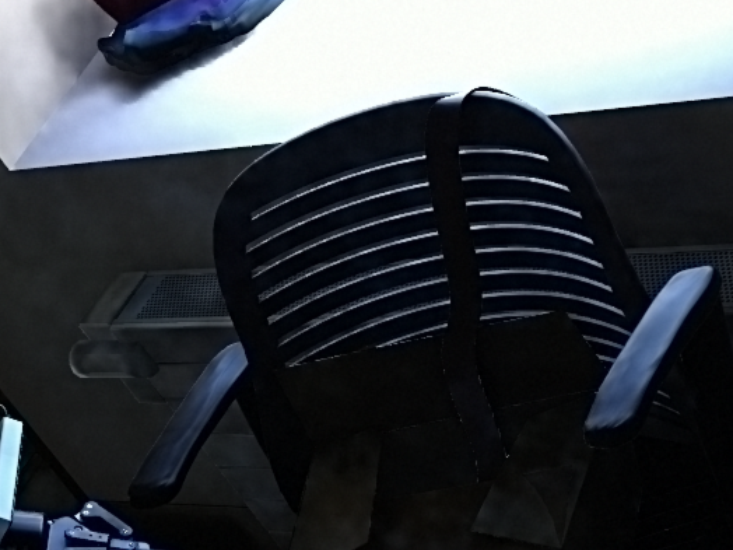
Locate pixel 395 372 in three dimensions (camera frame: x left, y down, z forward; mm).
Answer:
(-28, 97, 2386)

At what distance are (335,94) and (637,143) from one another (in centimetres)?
42.3

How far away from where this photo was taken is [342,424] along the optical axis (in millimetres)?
2450

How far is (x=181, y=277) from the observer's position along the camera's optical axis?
2.881 m

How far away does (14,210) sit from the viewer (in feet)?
9.816

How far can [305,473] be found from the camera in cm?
251.7

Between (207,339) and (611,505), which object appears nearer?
(611,505)

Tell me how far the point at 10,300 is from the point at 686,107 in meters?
1.186

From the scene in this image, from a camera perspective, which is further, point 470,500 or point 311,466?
point 311,466

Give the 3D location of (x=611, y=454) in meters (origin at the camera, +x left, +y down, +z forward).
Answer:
(-0.235, 0.171, 2.302)

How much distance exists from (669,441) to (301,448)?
381mm

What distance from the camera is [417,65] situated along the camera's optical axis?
259.8cm

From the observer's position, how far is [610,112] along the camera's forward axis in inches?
92.07

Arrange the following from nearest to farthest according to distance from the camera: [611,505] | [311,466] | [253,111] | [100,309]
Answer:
[611,505], [311,466], [253,111], [100,309]

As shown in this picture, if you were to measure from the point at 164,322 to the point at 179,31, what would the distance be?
1.143 ft

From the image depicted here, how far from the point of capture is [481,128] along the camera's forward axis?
2.271 m

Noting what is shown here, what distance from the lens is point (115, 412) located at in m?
3.254
